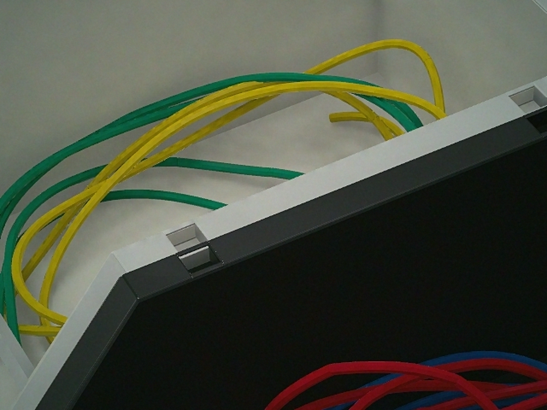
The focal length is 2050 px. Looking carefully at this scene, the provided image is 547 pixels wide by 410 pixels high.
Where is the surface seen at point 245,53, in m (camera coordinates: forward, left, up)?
(0.580, 0.008, 0.043)

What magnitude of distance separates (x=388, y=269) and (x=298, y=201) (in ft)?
0.096

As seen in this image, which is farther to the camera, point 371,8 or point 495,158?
point 371,8

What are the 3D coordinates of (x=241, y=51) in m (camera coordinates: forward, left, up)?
(0.578, 0.009, 0.043)

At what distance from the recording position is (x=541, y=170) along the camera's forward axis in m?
0.480

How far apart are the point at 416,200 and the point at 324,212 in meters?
0.022

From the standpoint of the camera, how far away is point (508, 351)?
517mm

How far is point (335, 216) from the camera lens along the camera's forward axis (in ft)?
1.501

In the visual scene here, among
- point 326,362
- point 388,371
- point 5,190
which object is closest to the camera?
point 388,371

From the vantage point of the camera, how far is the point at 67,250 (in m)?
0.561

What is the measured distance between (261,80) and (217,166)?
0.094 ft

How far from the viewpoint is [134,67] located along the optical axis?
56.2cm

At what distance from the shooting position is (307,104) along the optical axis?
0.601 m

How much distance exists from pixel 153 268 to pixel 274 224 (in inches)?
1.16

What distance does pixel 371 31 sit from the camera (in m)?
0.599

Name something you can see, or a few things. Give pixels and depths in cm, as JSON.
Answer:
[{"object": "red cable", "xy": [367, 395], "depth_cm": 47.5}, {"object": "green cable", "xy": [142, 114], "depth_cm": 57.0}, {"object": "yellow cable", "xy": [187, 114], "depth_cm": 56.6}]

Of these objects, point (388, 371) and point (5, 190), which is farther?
point (5, 190)

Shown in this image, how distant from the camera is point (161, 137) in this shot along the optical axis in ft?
1.828
